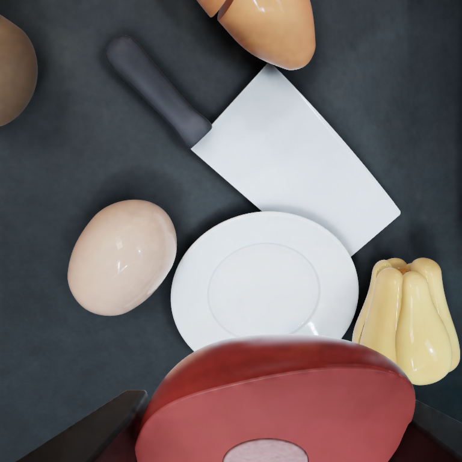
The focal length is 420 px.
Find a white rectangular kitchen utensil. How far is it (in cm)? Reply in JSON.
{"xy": [258, 147], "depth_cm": 20.1}
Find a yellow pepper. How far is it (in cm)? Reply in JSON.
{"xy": [408, 332], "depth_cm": 19.4}
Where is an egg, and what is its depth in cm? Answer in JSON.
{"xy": [123, 278], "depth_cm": 17.9}
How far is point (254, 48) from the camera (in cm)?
16.8
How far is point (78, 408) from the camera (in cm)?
25.6
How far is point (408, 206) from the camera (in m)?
0.222
